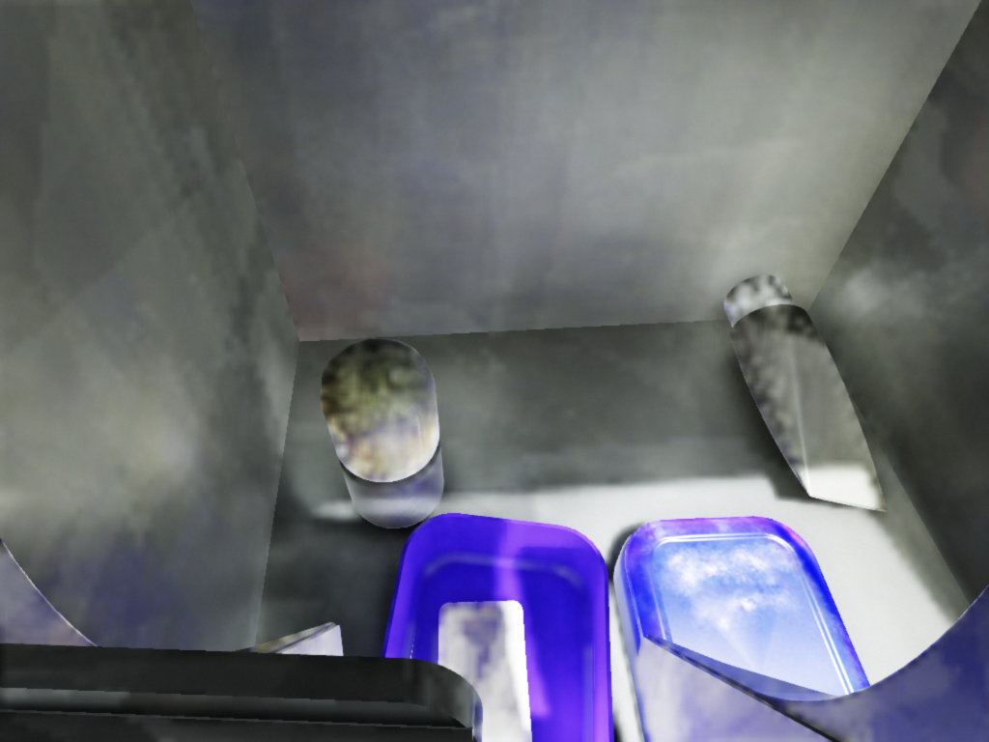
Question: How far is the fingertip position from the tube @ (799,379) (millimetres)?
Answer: I estimate 159 millimetres.

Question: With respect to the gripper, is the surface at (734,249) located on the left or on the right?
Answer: right

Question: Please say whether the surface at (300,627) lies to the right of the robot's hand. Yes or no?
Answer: no

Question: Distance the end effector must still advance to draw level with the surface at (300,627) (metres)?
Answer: 0.035 metres ahead.

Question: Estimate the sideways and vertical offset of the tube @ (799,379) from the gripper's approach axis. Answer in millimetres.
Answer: The gripper should go 115 millimetres to the right and 17 millimetres up.

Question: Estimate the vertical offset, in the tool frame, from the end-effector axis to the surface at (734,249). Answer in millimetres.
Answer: The gripper's vertical error to the surface at (734,249), expressed in its own frame, is 54 millimetres up.

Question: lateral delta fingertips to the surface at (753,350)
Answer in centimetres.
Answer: Roughly 10.3 centimetres to the right.

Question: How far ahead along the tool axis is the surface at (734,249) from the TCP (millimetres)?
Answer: 152 millimetres.

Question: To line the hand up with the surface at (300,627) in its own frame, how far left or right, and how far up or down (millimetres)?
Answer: The alignment correction needed for the surface at (300,627) in the end effector's frame is 62 millimetres to the left and 36 millimetres down.

